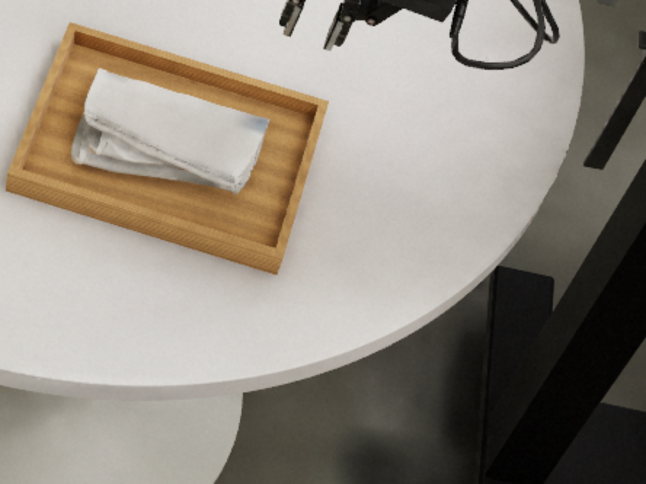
[request] Is the gap between the camera and the wooden tray at (227, 249) smaller than 6.6 feet? Reply YES or NO.
[reply] YES
[request] Depth reading at the spot at pixel (461, 307)? In feet, please.
[reply] 8.3
[request] Which object has the greater depth, the spot at pixel (307, 435) or the white folded towel at (136, 124)?
[reply] spot at pixel (307, 435)
[request] Is the gap between the camera and the spot at pixel (255, 148) smaller than 8 feet? Reply YES or NO.
[reply] YES
[request] Along the viewing direction, how far away is the spot at pixel (482, 180)? In feet, please.
[reply] 5.5
[request] Please tell me the depth of the spot at pixel (451, 204) as seen from the camera. In feet, please.
[reply] 5.4
[request] Which is more close to camera, the spot at pixel (191, 55) or the spot at pixel (553, 416)?
[reply] spot at pixel (191, 55)
